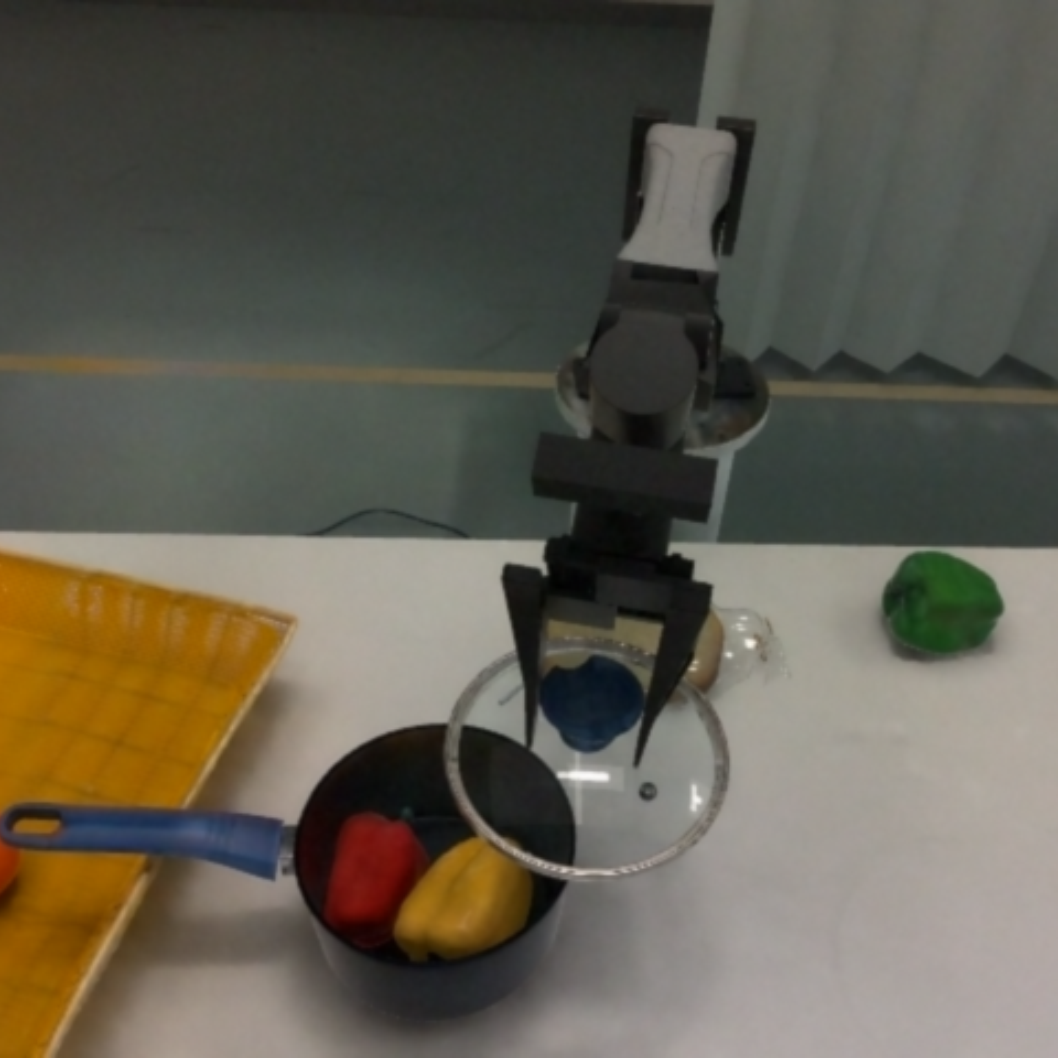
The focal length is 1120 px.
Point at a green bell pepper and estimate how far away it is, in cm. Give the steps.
Pixel: (957, 598)
Edge pixels: (890, 578), (991, 634)
Span in pixels = sqrt((991 - 890)^2 + (634 - 578)^2) = 115 px
True span ≈ 9.8 cm
Distance = focal length * true span / span in pixels = 1120 * 9.8 / 115 = 95.4 cm
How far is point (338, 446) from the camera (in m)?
2.330
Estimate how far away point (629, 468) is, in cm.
55.4
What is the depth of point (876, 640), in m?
0.957
